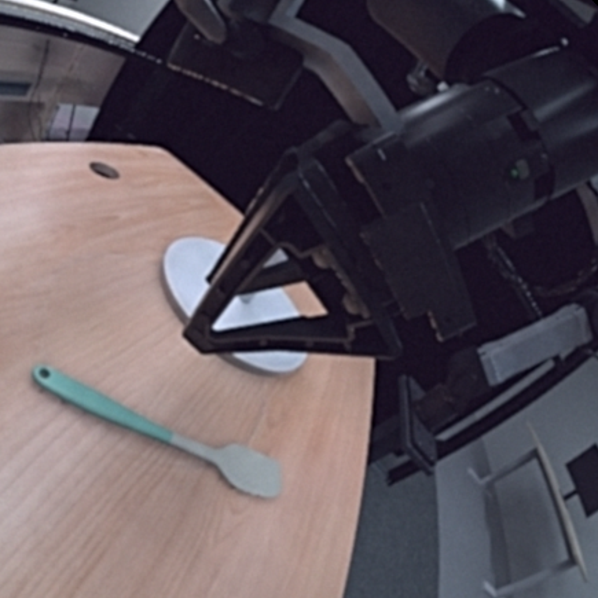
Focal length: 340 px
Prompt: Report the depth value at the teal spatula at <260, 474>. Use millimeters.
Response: Roughly 234 mm.

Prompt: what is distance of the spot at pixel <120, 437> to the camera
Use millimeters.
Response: About 178 mm.

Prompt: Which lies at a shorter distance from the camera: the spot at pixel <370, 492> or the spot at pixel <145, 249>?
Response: I'd say the spot at pixel <145, 249>.

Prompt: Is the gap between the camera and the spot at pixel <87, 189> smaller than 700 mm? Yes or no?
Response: yes

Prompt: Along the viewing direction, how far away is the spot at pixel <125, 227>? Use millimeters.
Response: Looks like 341 mm.

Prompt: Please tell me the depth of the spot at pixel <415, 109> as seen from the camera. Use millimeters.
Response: Roughly 104 mm.

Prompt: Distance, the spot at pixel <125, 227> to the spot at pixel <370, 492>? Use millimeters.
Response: approx 1488 mm

